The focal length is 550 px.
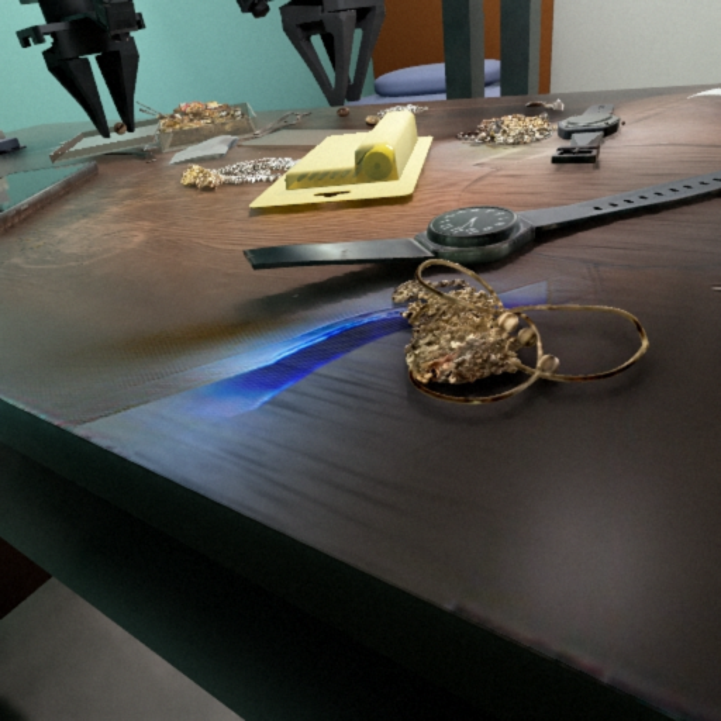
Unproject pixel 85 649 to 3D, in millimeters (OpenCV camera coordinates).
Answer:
(-468, 492, 927)

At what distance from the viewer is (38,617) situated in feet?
3.261

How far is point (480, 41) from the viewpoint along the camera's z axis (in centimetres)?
92.4

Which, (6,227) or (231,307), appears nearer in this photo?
(231,307)

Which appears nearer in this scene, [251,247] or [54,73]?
[251,247]

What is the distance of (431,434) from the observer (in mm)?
119

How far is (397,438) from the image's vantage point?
11.9 centimetres

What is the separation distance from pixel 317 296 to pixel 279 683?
22.7cm

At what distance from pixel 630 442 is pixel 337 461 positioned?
0.195ft

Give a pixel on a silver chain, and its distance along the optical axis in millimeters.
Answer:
(271, 165), 371 millimeters

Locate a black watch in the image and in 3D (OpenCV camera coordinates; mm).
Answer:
[578, 130], at (128, -136, 321)

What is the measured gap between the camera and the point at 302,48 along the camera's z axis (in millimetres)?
485

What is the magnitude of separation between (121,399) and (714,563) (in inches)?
5.40

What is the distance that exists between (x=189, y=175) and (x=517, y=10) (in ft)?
2.362

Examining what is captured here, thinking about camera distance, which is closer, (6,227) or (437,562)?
(437,562)

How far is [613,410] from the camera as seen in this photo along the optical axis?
11.8 cm

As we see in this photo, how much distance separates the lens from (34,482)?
36.7 centimetres

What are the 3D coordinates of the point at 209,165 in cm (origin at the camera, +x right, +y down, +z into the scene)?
(-11.5, -14.8, 41.4)

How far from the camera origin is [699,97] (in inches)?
15.04
